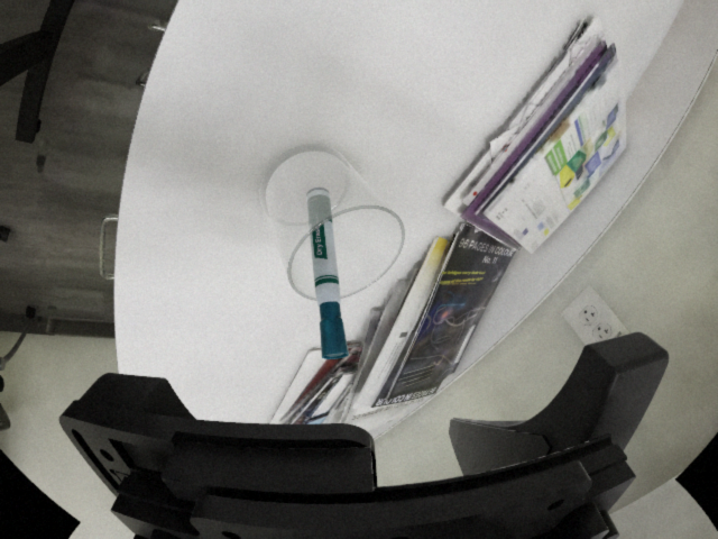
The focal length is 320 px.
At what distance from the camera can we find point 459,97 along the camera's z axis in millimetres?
251

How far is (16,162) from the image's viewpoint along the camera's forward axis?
583 mm

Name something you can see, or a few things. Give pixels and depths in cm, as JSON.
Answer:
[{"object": "dark magazine", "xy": [462, 285], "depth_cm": 46.1}, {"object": "clear glass cup", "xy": [373, 231], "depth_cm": 24.5}, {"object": "thin book", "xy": [560, 156], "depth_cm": 30.5}]

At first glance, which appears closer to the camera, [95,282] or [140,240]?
[140,240]

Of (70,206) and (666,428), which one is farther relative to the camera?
(70,206)

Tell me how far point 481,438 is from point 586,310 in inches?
19.02

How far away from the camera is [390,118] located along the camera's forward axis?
242mm

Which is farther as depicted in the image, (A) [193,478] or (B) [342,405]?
(B) [342,405]

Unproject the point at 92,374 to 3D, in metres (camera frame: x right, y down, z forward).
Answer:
(-1.180, 0.465, 1.028)

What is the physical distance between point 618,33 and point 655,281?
0.377 meters

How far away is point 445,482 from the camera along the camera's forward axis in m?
0.037

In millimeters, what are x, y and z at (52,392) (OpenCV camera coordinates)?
(-1290, 516, 840)

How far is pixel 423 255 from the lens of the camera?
0.413 m

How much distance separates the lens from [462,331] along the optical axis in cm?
53.2

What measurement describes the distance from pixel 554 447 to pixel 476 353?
1.848 ft

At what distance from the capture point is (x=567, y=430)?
5.6 cm

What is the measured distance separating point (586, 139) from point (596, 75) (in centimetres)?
8.4

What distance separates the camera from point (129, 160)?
0.552 feet
